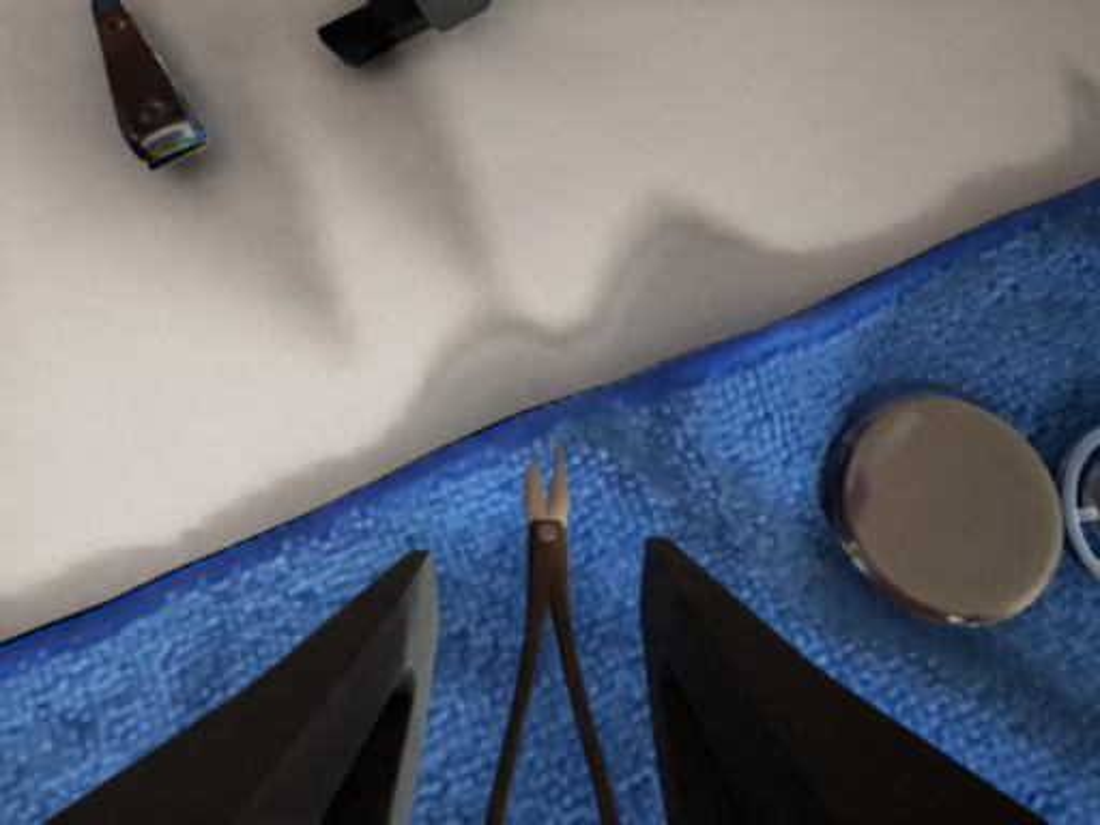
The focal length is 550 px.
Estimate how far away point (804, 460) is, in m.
0.102
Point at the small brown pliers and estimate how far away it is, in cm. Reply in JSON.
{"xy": [553, 529], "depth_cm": 9.5}
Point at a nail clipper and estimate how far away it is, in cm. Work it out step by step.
Position in the image: (147, 104)
Edges: (111, 98), (163, 66)
Apparent span = sqrt((163 - 111)^2 + (98 - 66)^2) = 61 px
Real span: about 1.2 cm
Distance = focal length * real span / apparent span = 550 * 1.2 / 61 = 10.8 cm
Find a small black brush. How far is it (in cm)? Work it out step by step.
Position in the image: (407, 22)
Edges: (362, 6), (386, 51)
Apparent span = sqrt((386 - 362)^2 + (51 - 6)^2) = 51 px
Real span: about 1.1 cm
Distance = focal length * real span / apparent span = 550 * 1.1 / 51 = 11.9 cm
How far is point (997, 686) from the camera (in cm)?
9.5
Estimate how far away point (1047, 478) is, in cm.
10.0
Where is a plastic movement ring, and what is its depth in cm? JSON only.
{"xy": [1066, 495], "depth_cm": 10.1}
